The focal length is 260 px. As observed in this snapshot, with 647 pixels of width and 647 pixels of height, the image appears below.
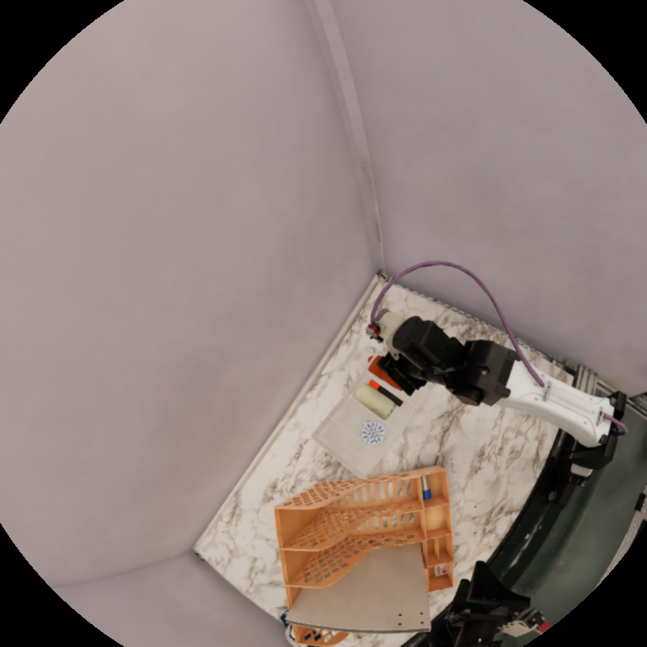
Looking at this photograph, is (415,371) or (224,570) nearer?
(415,371)

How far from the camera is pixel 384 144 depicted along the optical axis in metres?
0.397

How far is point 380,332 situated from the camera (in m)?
0.425

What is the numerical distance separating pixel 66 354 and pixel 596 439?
2.038 ft

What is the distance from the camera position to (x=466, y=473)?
0.517 metres

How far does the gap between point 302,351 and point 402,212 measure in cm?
40.4

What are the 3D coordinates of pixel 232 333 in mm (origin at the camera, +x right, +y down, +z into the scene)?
(-145, 15, 398)

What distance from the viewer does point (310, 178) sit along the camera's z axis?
1.252 ft

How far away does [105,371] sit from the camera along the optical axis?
22.9cm

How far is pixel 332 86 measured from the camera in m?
0.302

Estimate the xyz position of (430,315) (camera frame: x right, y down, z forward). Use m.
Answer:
(0.312, -0.023, 0.718)

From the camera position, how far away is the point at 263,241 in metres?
0.367

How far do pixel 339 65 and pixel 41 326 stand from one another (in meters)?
0.528

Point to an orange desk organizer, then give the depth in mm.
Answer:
[292,520], 402 mm

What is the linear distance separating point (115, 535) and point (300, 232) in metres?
0.716

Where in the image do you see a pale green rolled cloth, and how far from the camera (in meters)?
(370, 394), 0.635 meters

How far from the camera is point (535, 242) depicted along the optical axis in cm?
37.1

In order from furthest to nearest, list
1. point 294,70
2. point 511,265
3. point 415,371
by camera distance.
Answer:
point 511,265
point 415,371
point 294,70

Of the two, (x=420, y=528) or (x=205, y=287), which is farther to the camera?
(x=420, y=528)
